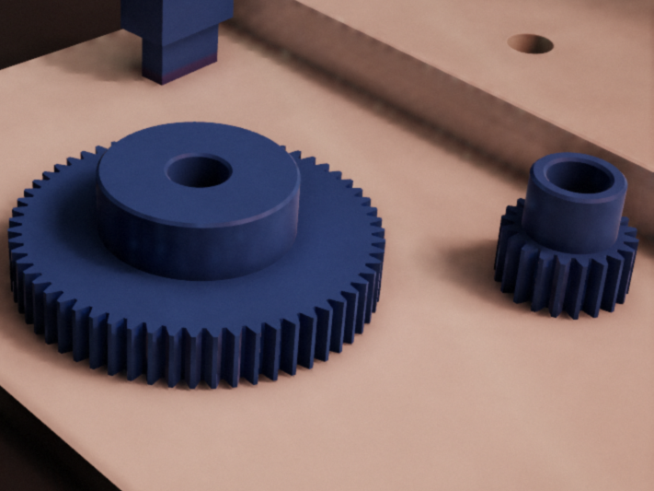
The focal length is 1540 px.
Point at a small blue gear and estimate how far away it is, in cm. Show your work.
Location: (561, 254)
Edge pixels: (552, 316), (585, 153)
Size in the image = √((585 - 552)² + (316 - 153)²) = 166 px
Physical size ≈ 2.7 cm
Distance from the camera = focal length × physical size / size in the image = 1540 × 2.7 / 166 = 25.0 cm
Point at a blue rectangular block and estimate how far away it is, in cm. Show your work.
Location: (182, 4)
Edge pixels: (120, 6), (233, 6)
Size in the image = 233 - 120 = 113 px
Physical size ≈ 2.4 cm
Distance from the camera = focal length × physical size / size in the image = 1540 × 2.4 / 113 = 32.7 cm
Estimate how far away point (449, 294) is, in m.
0.257
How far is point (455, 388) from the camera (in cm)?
23.6
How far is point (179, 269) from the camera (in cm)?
24.0
